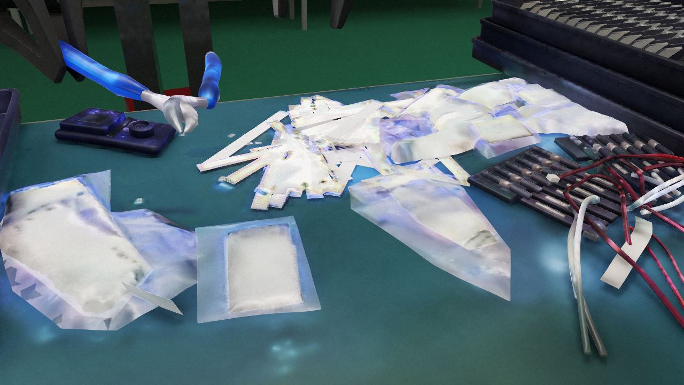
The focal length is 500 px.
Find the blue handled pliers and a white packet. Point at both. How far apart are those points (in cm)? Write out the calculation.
Blue handled pliers: at (71, 56), depth ≈ 26.7 cm
White packet: at (242, 266), depth ≈ 34.8 cm
Gap across the image ≈ 14.3 cm
Depth gap = 34.8 − 26.7 = 8.1 cm
Straight-line distance = √(gap across the image² + depth gap²) = √(14.3² + 8.1²) = 16.4 cm
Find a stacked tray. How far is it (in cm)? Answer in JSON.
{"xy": [613, 54], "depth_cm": 57.4}
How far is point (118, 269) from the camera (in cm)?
33.2
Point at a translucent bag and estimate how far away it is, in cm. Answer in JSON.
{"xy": [409, 216], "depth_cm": 40.7}
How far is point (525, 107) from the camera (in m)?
0.588
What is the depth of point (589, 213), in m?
0.413
